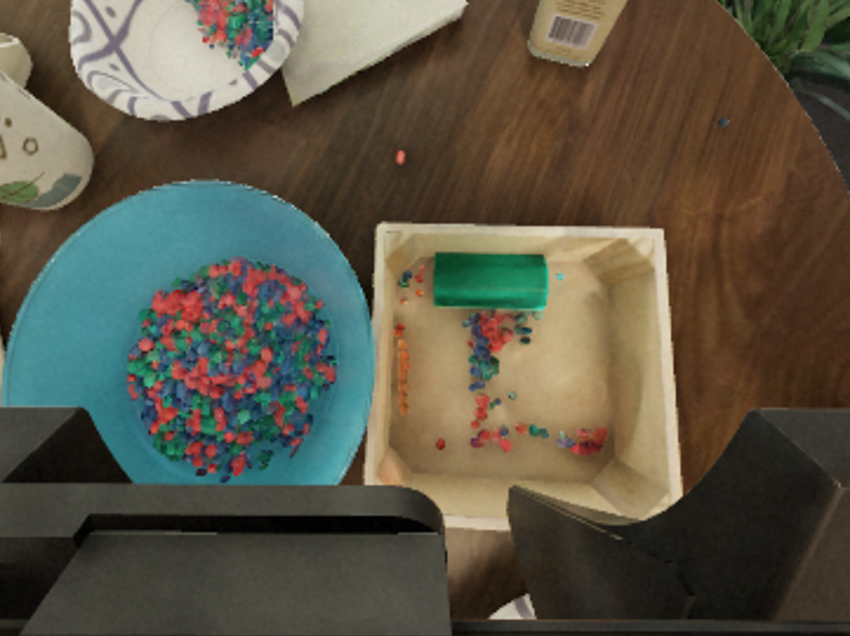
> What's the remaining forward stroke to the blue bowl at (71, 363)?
8.7 centimeters.
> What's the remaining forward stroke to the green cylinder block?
10.6 centimeters.
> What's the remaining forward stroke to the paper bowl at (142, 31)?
24.2 centimeters.
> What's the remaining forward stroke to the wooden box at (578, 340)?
11.0 centimeters.
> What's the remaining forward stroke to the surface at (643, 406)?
6.0 centimeters.
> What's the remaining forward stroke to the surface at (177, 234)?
12.4 centimeters.
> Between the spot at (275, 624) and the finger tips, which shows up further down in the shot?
The spot at (275, 624).
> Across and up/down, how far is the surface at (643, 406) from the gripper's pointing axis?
Right by 11.1 centimeters; down by 1.3 centimeters.
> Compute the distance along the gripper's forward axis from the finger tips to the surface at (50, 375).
7.7 centimeters.
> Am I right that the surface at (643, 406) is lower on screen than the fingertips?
No.
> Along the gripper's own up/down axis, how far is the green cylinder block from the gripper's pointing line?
Up by 3.1 centimeters.
